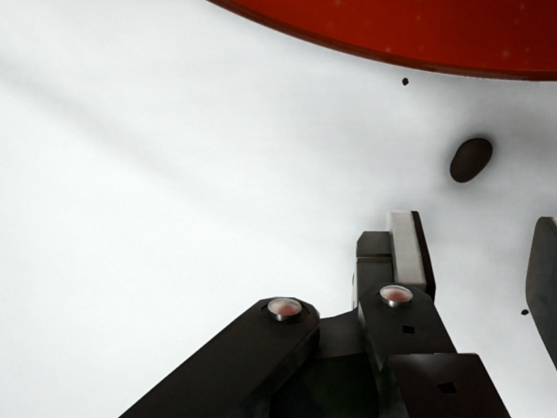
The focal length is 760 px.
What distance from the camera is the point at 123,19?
16.7 cm

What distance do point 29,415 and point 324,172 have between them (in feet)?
0.43

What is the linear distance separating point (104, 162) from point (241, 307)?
5.6cm

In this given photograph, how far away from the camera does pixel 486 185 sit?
182mm

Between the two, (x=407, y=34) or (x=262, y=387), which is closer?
(x=262, y=387)

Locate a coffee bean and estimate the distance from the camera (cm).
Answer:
(465, 159), 17.4 cm

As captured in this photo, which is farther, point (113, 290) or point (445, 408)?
point (113, 290)

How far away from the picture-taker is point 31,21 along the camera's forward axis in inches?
6.68

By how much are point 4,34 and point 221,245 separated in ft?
0.24

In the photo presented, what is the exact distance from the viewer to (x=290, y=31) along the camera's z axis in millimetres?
128

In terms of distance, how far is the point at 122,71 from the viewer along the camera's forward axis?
0.17 metres

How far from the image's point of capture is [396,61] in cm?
12.9

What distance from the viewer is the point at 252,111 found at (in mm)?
177

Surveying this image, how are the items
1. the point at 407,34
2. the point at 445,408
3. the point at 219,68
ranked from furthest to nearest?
the point at 219,68
the point at 407,34
the point at 445,408

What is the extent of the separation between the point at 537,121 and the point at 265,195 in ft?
0.22

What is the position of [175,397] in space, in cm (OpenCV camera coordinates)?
(-1.4, 2.5, 10.0)

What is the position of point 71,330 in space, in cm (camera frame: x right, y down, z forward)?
(-6.0, 3.5, 22.1)

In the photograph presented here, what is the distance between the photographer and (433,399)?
0.09 metres
